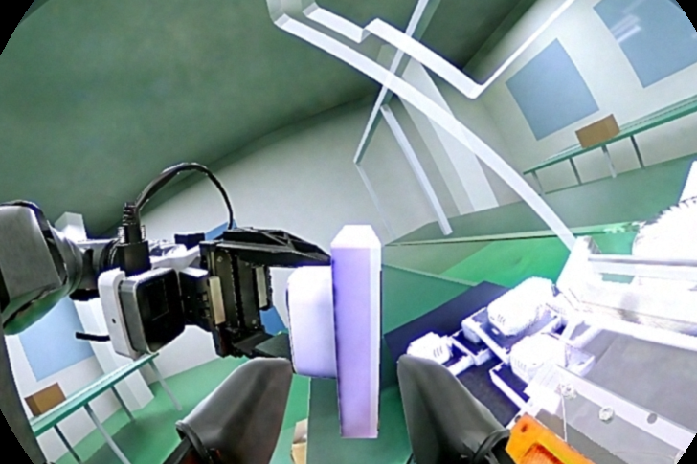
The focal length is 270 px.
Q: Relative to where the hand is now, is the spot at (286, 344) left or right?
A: left
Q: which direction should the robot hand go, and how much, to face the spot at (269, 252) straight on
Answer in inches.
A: left: 1.5 inches, then up: 1.2 inches
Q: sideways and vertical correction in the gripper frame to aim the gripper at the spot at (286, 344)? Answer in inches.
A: left: 1.5 inches, then down: 1.1 inches
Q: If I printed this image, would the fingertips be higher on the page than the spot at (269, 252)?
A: no
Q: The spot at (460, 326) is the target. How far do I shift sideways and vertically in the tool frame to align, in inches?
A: right: 7.2 inches, then down: 6.0 inches
